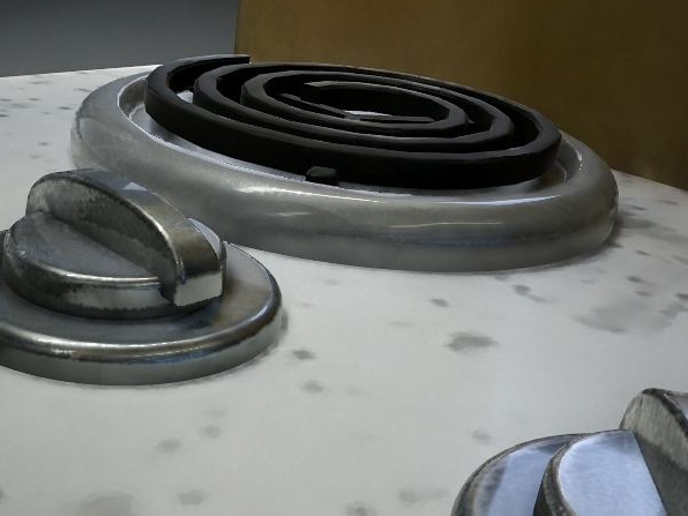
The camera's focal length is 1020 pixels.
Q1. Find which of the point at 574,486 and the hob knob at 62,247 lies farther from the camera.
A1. the hob knob at 62,247

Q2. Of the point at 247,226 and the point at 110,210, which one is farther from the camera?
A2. the point at 247,226

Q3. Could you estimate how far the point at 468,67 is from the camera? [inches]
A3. 12.6 in

